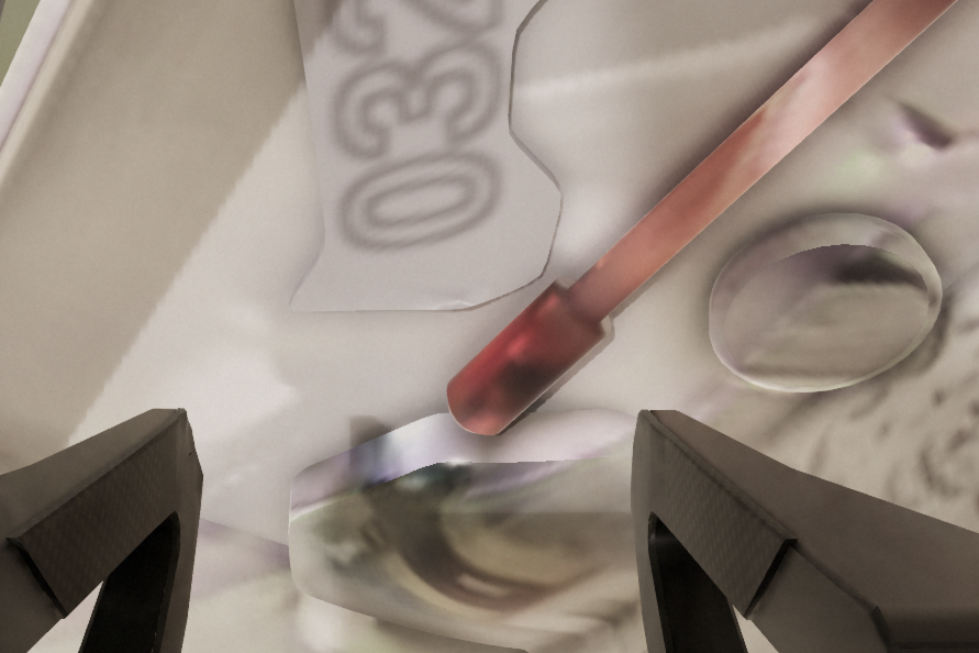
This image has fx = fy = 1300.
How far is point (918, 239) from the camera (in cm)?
21.9
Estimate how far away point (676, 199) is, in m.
0.204
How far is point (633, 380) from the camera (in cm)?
24.3
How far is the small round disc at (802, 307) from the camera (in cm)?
21.4
